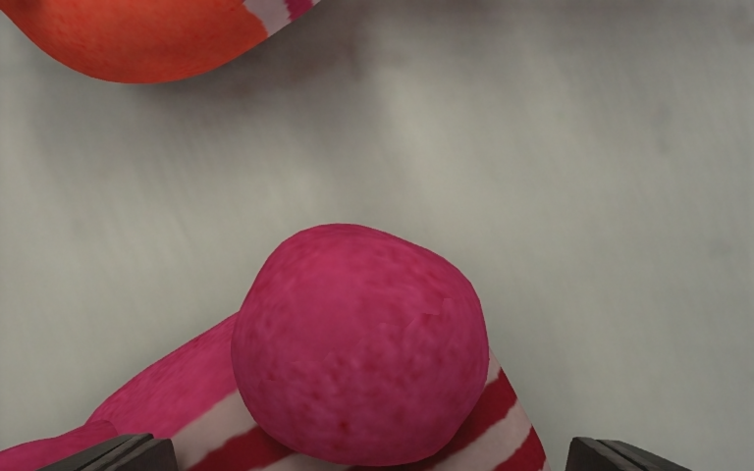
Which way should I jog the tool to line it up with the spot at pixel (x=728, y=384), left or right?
Right.
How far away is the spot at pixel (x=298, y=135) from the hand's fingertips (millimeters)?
84 millimeters.
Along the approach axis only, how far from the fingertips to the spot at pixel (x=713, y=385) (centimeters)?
5.0 centimeters.
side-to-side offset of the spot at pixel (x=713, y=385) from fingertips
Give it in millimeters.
78 millimeters to the right.
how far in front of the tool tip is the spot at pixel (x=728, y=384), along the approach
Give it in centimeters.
5.0 centimeters.
